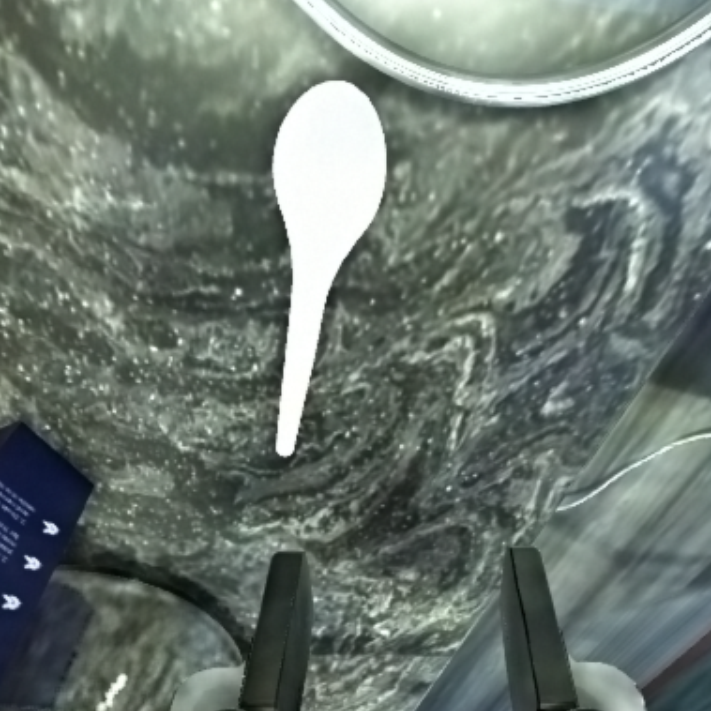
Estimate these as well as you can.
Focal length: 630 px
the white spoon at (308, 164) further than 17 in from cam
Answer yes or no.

No

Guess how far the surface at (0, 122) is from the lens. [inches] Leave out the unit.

8.5

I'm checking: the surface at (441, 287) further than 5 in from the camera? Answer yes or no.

Yes

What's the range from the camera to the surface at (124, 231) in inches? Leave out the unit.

9.1

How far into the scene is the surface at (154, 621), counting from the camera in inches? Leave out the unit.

11.9

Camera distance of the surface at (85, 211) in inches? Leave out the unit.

9.0

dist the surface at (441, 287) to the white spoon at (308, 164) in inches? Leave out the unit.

2.4

